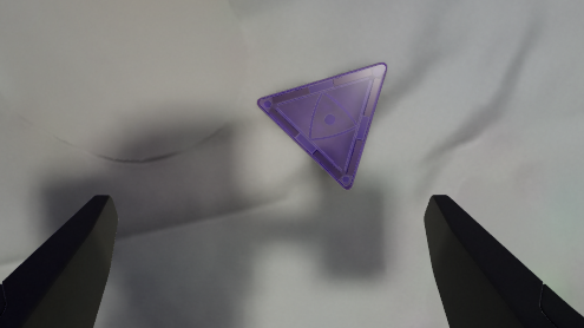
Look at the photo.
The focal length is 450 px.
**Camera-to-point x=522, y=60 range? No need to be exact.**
About 25 centimeters

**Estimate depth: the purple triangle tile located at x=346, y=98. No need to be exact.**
About 25 centimeters

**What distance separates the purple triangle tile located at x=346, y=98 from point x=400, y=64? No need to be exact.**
About 3 centimeters

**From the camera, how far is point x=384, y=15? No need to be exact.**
About 24 centimeters

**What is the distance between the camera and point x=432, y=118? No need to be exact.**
About 25 centimeters

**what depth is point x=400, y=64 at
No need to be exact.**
About 25 centimeters

